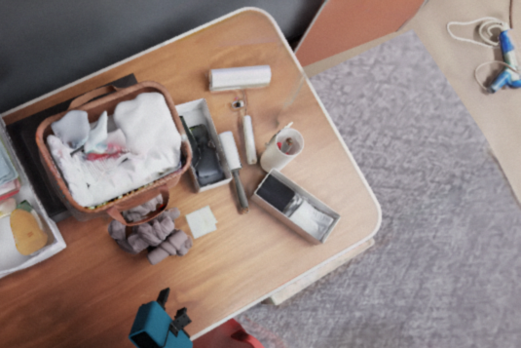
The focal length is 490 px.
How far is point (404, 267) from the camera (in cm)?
209.5
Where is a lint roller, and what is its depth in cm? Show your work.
Location: (234, 154)
Edges: (224, 131), (249, 210)
Size in pixels = √((249 − 224)² + (210 − 131)²) = 83 px
Real size ≈ 21.8 cm
Depth = focal length × real size ÷ size in pixels = 490 × 21.8 ÷ 83 = 128.7 cm
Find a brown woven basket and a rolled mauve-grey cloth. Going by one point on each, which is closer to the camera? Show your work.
Brown woven basket: at (53, 174), depth ≈ 99.7 cm
Rolled mauve-grey cloth: at (154, 255), depth ≈ 118.7 cm
Comparison: 99.7 < 118.7
Answer: brown woven basket
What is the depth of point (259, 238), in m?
1.302
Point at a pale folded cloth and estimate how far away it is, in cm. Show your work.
Location: (197, 221)
Edges: (189, 227), (214, 216)
Size in pixels = √((214 − 189)² + (227 − 216)²) = 27 px
Real size ≈ 7.3 cm
Depth = focal length × real size ÷ size in pixels = 490 × 7.3 ÷ 27 = 132.5 cm
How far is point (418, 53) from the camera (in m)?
2.244
